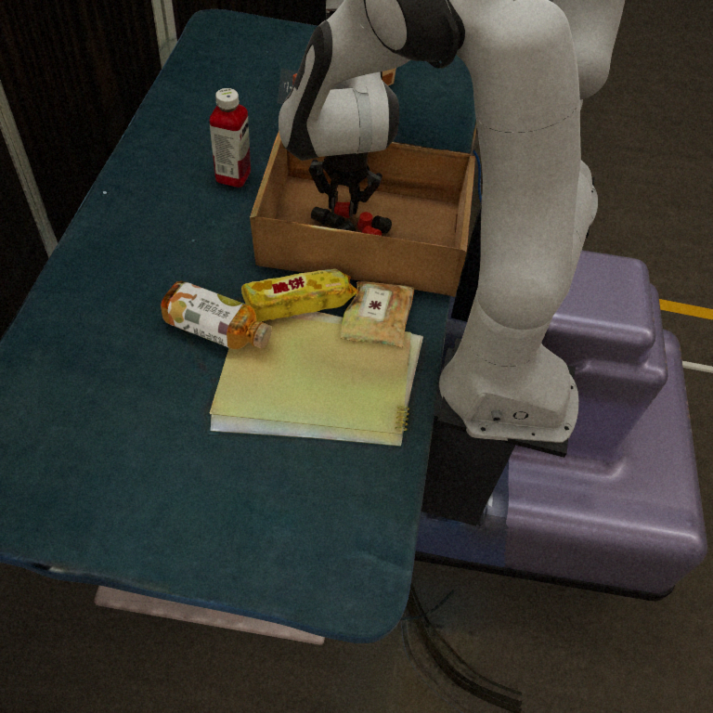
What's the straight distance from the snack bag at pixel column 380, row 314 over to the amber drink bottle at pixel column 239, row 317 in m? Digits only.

0.24

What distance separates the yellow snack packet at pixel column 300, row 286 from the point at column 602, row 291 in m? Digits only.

0.54

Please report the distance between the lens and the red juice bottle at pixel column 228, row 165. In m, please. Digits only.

1.42

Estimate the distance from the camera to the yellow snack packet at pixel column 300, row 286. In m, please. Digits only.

1.25

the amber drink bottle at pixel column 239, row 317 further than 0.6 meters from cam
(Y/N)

Y

